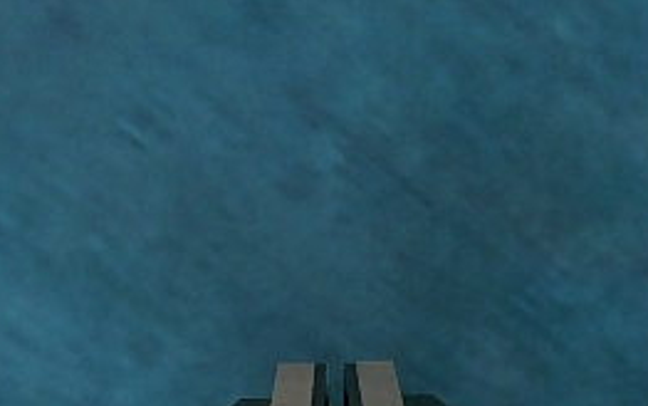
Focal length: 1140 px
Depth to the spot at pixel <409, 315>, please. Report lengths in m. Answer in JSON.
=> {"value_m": 0.175}
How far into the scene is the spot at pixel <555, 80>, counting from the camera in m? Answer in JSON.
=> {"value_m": 0.162}
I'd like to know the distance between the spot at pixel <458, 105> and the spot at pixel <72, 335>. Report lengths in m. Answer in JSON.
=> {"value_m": 0.068}
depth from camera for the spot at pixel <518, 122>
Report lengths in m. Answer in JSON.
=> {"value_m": 0.164}
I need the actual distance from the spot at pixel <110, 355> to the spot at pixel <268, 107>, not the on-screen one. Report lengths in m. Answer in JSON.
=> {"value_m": 0.047}
